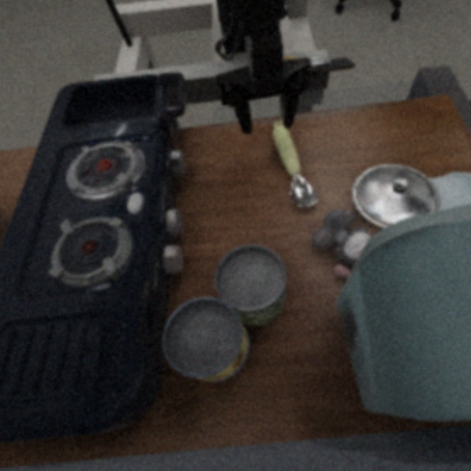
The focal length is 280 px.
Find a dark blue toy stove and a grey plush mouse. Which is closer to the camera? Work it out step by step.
Dark blue toy stove: pixel (97, 314), depth ≈ 24.0 cm
Grey plush mouse: pixel (349, 254), depth ≈ 27.6 cm
Depths: 24.0 < 27.6
Closer to the camera: dark blue toy stove
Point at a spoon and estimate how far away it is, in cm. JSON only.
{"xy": [287, 149], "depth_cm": 35.0}
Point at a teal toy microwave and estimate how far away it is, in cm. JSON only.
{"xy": [424, 288], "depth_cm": 12.9}
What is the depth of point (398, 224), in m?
0.142
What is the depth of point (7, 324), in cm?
24.0
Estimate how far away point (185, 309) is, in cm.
23.3
